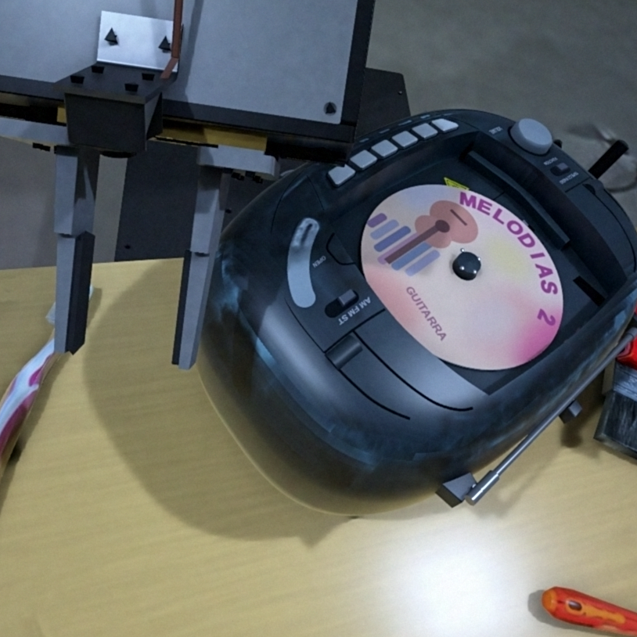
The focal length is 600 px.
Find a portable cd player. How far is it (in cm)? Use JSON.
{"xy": [313, 318], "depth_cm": 27.4}
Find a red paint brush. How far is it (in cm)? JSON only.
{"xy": [631, 438], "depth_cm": 43.0}
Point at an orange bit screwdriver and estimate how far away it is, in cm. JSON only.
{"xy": [629, 620], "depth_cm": 36.1}
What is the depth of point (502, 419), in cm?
28.0
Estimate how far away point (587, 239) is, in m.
0.356
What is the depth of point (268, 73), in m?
0.205
